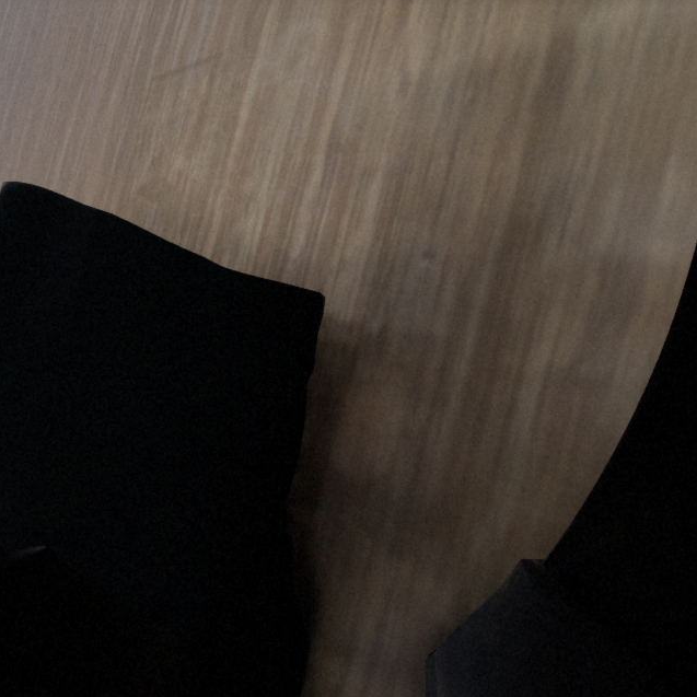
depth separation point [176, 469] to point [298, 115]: 1.6 in
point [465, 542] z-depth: 3.6 in
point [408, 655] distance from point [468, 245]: 3.7 in
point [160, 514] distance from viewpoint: 3.9 in
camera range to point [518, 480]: 3.4 in
